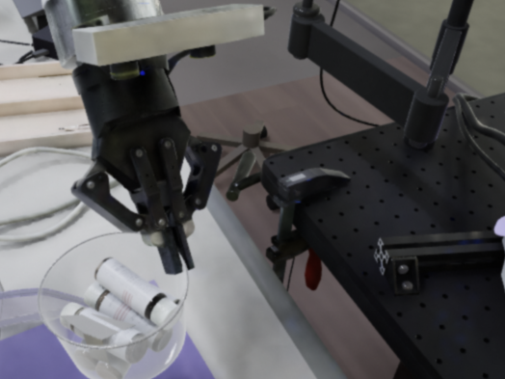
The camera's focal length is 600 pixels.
(1) Hey, how wide's the small bottle at (134, 297)? I need it in centimetres. Digits only.
Solution: 2.3
(2) Checking: how far is the small bottle at (134, 297) from my camera right now? I need it in centimetres. Digits only.
Solution: 46.6
